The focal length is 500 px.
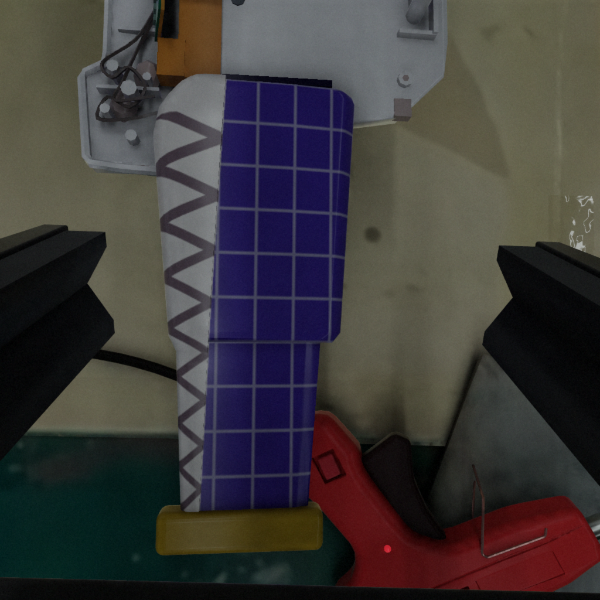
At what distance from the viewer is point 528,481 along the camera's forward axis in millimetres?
246

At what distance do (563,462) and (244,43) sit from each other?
235 millimetres

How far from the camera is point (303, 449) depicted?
0.414 feet

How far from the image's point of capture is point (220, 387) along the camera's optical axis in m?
0.124

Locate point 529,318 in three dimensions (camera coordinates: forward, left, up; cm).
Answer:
(9.2, -4.2, -0.3)

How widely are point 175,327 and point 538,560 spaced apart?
18.6 cm

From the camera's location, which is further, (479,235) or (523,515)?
(479,235)

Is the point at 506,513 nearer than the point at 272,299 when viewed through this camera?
No

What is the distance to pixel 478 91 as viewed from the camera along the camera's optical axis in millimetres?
263

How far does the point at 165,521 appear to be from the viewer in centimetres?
11.9

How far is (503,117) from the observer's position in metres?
0.262

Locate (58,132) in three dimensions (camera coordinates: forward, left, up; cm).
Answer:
(25.7, 12.4, 8.6)

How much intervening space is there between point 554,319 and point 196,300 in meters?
0.078

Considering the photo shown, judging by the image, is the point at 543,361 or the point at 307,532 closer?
the point at 543,361

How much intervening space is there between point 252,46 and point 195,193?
0.164ft

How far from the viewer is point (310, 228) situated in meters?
0.127

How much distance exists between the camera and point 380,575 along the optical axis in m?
0.221
